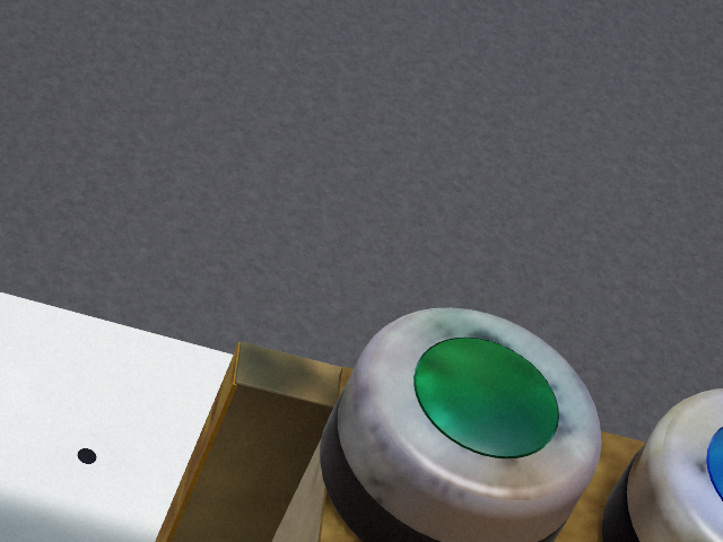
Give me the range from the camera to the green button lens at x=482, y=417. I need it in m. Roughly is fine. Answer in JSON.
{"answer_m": 0.6}
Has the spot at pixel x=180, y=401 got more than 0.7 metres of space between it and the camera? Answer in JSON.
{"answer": true}
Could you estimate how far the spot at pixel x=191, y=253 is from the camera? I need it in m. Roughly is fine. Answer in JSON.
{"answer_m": 2.4}
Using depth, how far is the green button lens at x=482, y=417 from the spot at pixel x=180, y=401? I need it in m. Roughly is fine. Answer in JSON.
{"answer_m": 0.6}
